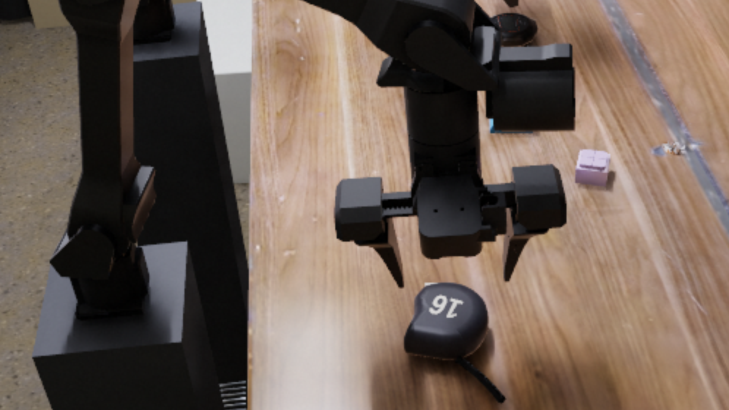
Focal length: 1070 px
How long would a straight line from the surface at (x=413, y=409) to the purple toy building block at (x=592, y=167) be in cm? About 34.9 centimetres.
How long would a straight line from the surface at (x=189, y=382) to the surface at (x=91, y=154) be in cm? About 25.7 centimetres.
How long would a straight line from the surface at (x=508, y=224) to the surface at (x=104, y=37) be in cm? About 36.3 centimetres.
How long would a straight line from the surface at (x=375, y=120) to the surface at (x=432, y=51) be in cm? About 47.0 centimetres.
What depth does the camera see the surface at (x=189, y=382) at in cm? About 102.9 centimetres.
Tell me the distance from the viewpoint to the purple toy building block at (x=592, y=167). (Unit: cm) About 111.4 centimetres.
